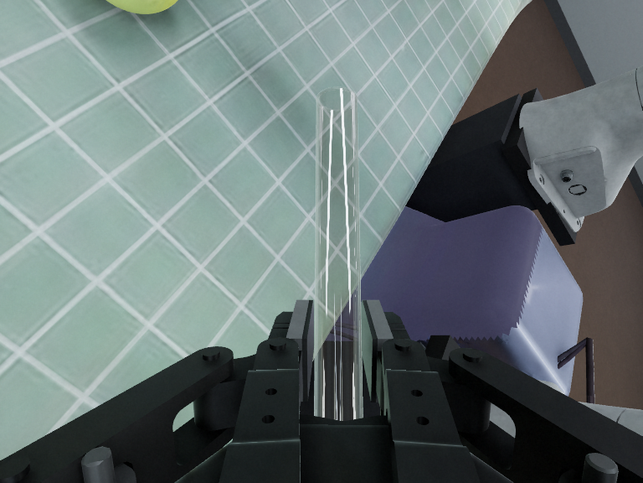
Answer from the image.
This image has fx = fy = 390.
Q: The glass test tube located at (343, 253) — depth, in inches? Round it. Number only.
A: 6
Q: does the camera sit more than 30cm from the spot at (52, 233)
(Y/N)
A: N.
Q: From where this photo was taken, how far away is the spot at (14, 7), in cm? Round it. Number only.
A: 22
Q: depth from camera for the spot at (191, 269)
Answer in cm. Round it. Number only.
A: 26
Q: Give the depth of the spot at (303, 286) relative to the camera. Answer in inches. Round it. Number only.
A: 12
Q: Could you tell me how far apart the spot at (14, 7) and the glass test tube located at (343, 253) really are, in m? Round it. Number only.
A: 0.23
